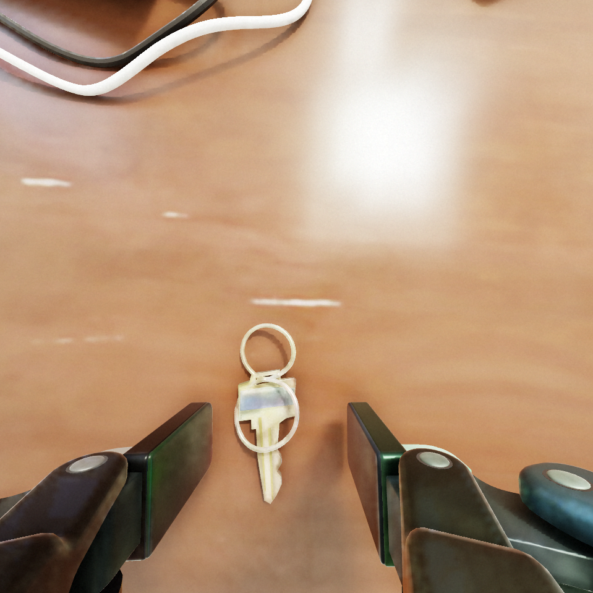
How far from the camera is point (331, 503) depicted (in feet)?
0.312

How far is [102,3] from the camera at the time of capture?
11.9 centimetres

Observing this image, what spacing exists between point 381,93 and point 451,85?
33 millimetres

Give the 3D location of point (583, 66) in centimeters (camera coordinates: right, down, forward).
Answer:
(13.4, -10.7, 11.6)

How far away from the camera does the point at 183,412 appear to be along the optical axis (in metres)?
0.075

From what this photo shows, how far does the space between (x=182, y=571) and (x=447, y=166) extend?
0.200 m

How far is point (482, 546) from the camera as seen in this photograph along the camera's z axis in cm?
2.2

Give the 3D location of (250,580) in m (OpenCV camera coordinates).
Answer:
(-0.018, 0.111, 0.092)

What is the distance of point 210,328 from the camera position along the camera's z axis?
103 millimetres

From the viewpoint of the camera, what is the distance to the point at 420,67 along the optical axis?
0.116m

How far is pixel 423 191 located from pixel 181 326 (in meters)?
0.120

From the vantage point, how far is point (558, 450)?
97 millimetres

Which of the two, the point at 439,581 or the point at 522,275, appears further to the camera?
the point at 522,275

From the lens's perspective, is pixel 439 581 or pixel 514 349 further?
pixel 514 349

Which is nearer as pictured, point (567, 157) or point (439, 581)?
point (439, 581)

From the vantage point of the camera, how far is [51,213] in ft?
0.355

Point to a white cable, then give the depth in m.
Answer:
[271,20], 0.109 m
